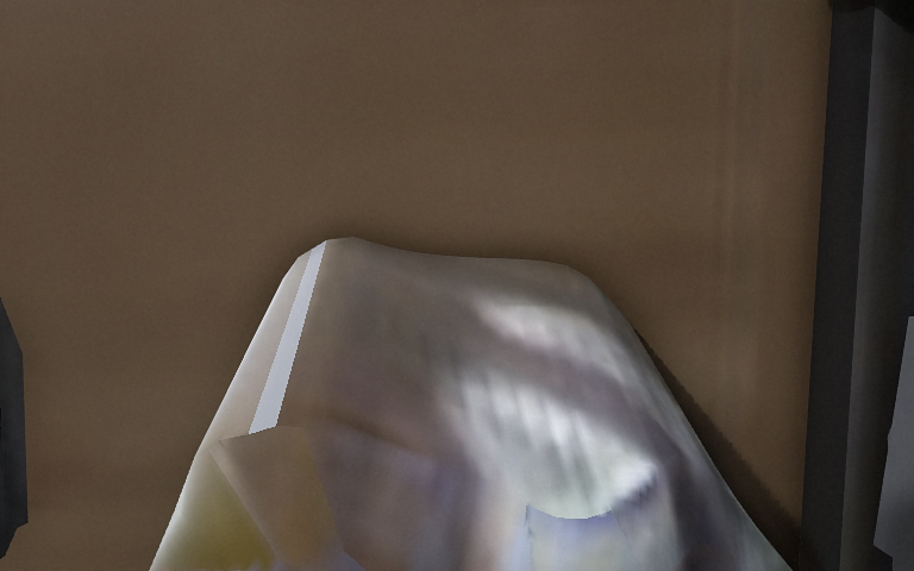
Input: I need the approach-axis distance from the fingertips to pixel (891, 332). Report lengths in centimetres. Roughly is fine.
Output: 2 cm
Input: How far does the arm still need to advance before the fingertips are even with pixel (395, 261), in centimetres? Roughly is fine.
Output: 3 cm
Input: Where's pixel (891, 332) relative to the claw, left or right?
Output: Right
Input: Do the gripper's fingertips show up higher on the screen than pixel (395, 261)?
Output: No
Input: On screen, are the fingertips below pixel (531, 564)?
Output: No
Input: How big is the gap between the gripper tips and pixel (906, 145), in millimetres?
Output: 59 mm
